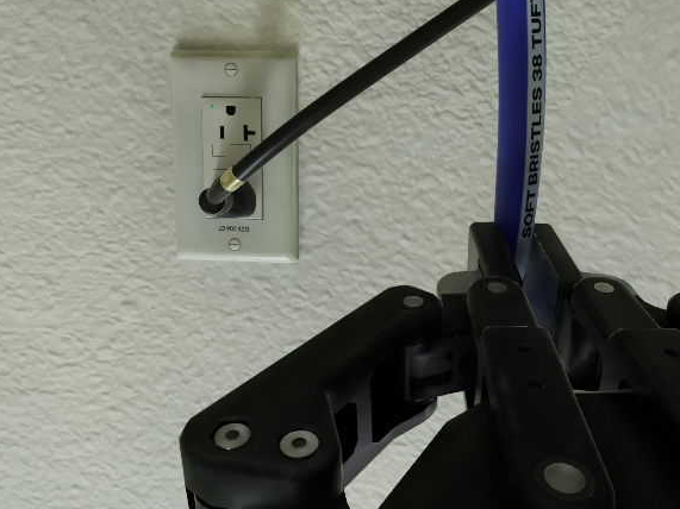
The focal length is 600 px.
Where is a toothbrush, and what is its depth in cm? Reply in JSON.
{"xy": [518, 167], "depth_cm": 14.8}
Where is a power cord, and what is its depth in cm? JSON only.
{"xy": [276, 139], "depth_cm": 25.0}
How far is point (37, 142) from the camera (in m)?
0.346
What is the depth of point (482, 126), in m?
0.331
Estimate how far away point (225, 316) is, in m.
0.355
